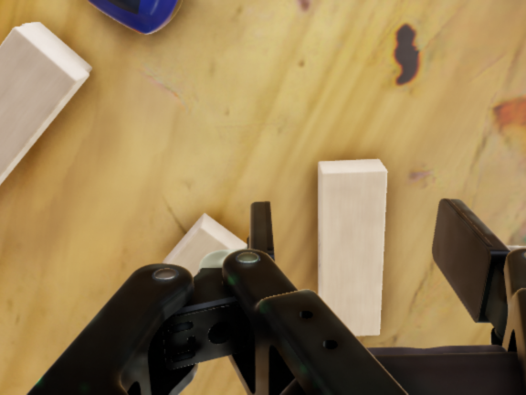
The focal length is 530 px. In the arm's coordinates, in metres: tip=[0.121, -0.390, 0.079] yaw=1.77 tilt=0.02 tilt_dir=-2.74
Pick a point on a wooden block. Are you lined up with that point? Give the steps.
Wooden block: at (345, 270)
Spot straight below the gripper: (337, 187)
Gap right in the image ≈ 0.005 m
Gap up in the image ≈ -0.036 m
Image right, in the arm's axes = (cos(yaw), sin(yaw)) = (cos(1.77), sin(1.77)) = (-0.198, 0.980)
Image up, in the arm's axes = (-sin(yaw), cos(yaw)) = (-0.980, -0.198)
Move = gap right × image right + gap up × image up = 0.005 × (-0.198, 0.980) + (-0.036) × (-0.980, -0.198) = (0.034, 0.012) m
Target = tip + move = (0.121, -0.390) + (0.034, 0.012) = (0.155, -0.378) m
Distance to move = √(0.034² + 0.012²) = 0.036 m
Lined up (within 0.02 m)? 0.036 ≥ 0.02, so no
